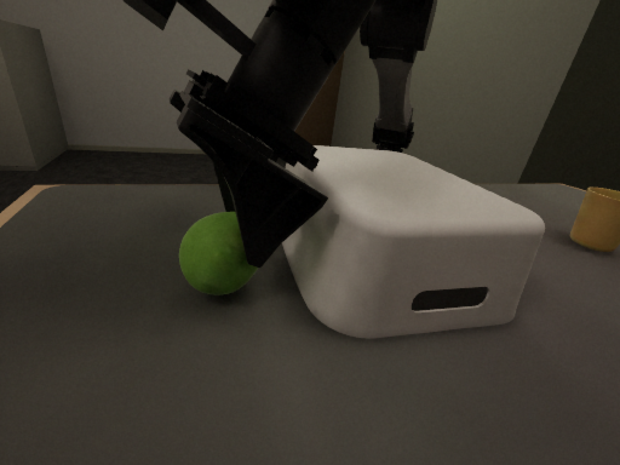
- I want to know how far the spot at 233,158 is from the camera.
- 17.3 centimetres.
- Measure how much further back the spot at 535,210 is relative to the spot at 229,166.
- 41.9 centimetres.
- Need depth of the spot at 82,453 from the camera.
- 14.3 centimetres.
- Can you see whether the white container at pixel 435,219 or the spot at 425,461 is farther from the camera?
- The white container at pixel 435,219.
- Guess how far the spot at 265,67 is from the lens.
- 18.5 centimetres.
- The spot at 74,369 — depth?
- 18.0 centimetres.
